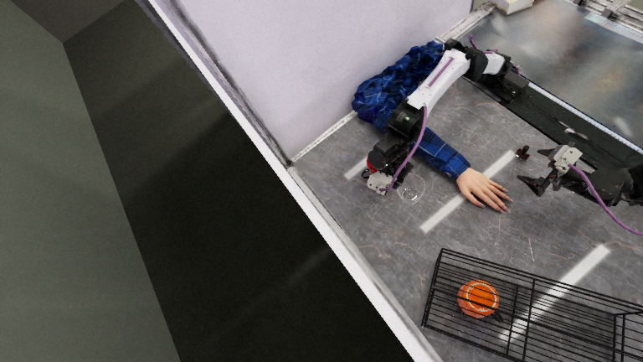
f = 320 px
Say how far the black wire rack at pixel <614, 345> is from the surface at <588, 88>. The distance from the black wire rack at pixel <614, 345> to the surface at <588, 88> is 77.8 centimeters.
For the log: distance between the surface at <603, 289> and the surface at <539, 45>? The Euclidean distance from the surface at <603, 289> to the surface at <539, 45> measures 85.0 centimeters.
Give me the depth of the black wire rack at pixel <614, 345>. From the lens, the black wire rack at pixel <614, 345> is about 75.7 centimeters away.
In terms of distance from the camera, by what margin does the surface at <539, 45> exceed the surface at <603, 289>? In this image, the surface at <539, 45> is behind the surface at <603, 289> by roughly 34.1 centimeters.
Which is nearer in depth, the surface at <539, 357> or the surface at <577, 31>? In the comparison between the surface at <539, 357> and the surface at <577, 31>, the closer to the camera is the surface at <539, 357>.
